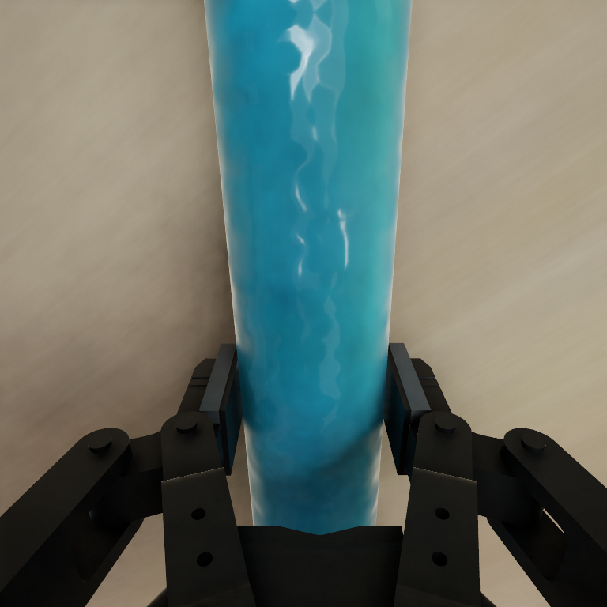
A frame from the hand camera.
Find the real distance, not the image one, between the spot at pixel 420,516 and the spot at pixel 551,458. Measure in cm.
approx. 3.9 centimeters
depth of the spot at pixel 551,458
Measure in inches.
approx. 3.9 inches
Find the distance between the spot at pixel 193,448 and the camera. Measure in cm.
approx. 10.3 centimeters
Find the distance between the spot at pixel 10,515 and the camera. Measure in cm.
approx. 8.6 centimeters
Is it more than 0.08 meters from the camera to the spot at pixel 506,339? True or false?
true
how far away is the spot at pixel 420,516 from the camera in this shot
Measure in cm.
approx. 8.0 centimeters
